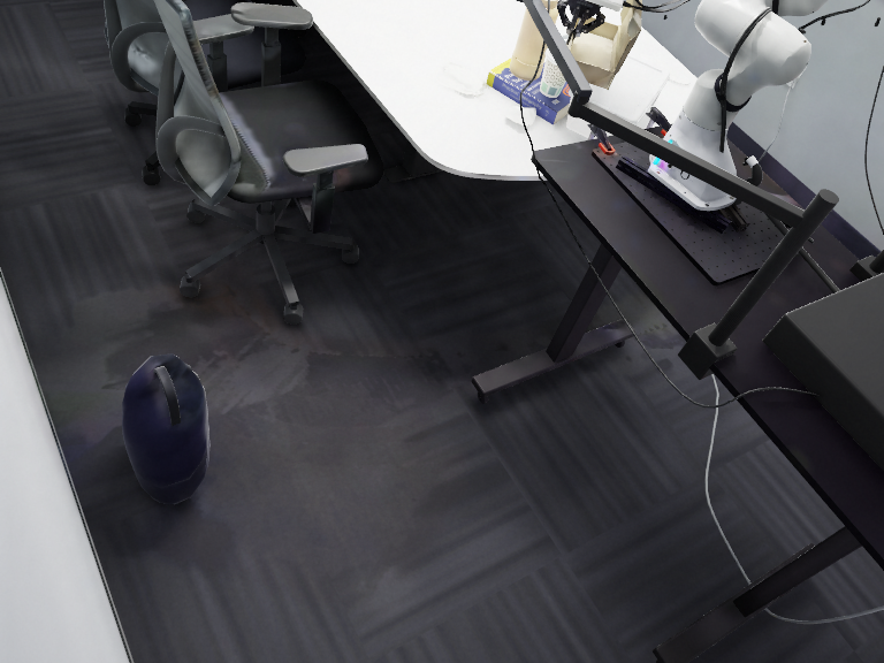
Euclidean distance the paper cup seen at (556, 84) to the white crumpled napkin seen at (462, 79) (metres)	0.3
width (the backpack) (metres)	0.2
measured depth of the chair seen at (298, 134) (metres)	2.2
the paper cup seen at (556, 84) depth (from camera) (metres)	2.1
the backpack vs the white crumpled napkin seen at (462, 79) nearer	backpack
